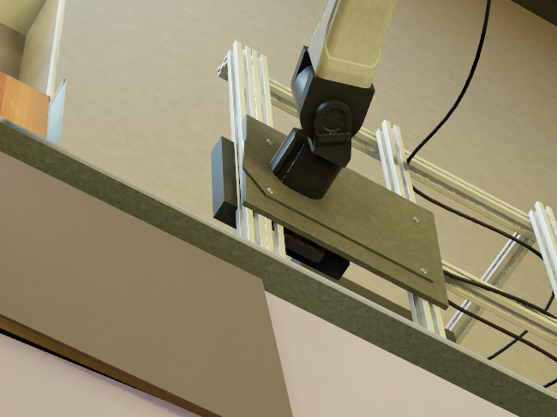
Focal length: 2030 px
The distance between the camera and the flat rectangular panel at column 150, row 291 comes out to 1.4 m.
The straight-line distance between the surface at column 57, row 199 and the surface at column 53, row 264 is 0.1 m.
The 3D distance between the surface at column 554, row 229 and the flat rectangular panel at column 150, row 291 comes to 1.0 m.
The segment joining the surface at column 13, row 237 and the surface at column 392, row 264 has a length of 0.7 m.
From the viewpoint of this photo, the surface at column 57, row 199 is 1.4 m away.
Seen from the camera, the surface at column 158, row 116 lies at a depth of 3.5 m.
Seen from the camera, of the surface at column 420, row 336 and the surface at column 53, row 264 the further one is the surface at column 420, row 336.
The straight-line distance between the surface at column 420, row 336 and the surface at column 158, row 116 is 2.0 m.
